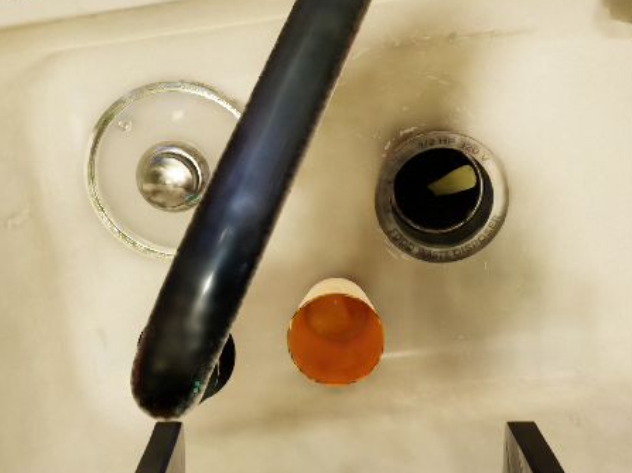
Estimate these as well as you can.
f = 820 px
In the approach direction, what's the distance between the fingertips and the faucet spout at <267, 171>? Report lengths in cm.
1.9 cm ahead.

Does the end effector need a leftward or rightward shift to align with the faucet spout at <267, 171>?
My answer: left.

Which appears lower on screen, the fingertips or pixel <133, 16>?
The fingertips are lower in the shot.

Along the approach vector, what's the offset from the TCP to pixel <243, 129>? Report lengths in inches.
Close to 1.1 in.

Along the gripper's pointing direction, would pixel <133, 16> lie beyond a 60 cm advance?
no

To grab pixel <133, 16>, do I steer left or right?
left

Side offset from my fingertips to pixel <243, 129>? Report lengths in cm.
Approximately 2.7 cm left.

